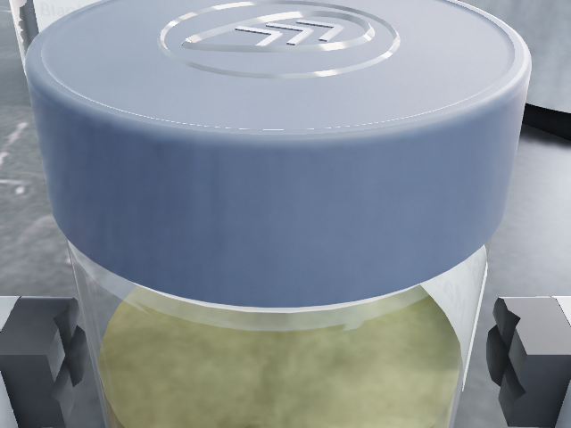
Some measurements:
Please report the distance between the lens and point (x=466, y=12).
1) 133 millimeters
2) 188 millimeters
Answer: 1) 133 millimeters
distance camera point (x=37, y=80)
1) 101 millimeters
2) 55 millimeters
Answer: 1) 101 millimeters
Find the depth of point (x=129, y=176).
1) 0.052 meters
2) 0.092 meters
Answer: 2) 0.092 meters
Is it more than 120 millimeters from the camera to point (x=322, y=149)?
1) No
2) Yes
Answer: 1) No
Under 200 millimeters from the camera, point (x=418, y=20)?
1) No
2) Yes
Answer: 2) Yes
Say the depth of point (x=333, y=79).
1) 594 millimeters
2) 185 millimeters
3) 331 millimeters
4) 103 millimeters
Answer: 4) 103 millimeters
